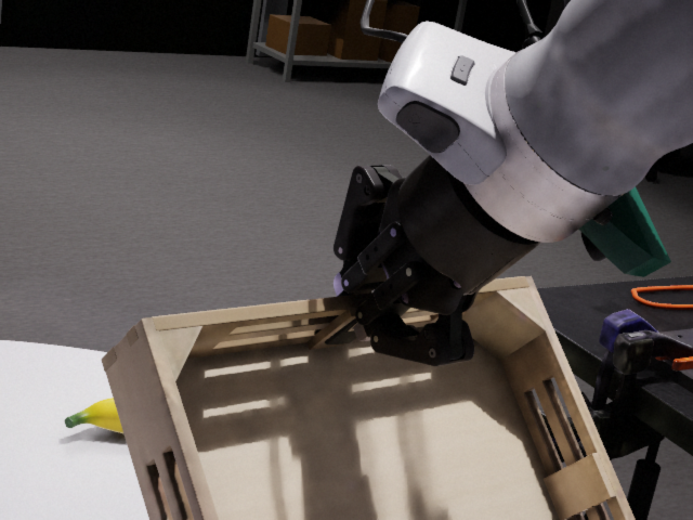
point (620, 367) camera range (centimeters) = 112
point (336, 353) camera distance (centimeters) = 78
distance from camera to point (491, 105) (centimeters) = 60
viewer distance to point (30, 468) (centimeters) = 98
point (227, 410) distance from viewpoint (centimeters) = 72
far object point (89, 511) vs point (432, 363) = point (89, 511)
